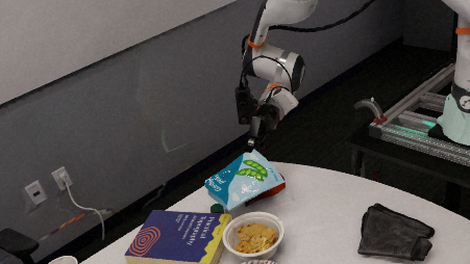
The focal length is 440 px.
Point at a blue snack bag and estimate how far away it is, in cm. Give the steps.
Pixel: (256, 170)
Edges: (210, 197), (270, 164)
Size in the image = √((270 − 210)² + (197 − 164)²) = 68 px
Physical size ≈ 18.4 cm
Depth = focal length × physical size / size in the image = 440 × 18.4 / 68 = 119.1 cm
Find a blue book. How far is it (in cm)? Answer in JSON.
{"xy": [153, 244], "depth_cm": 115.9}
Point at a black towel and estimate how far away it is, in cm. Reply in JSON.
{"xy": [409, 240], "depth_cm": 99.8}
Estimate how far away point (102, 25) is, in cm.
205.6
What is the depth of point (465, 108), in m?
1.029
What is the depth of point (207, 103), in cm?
264.1
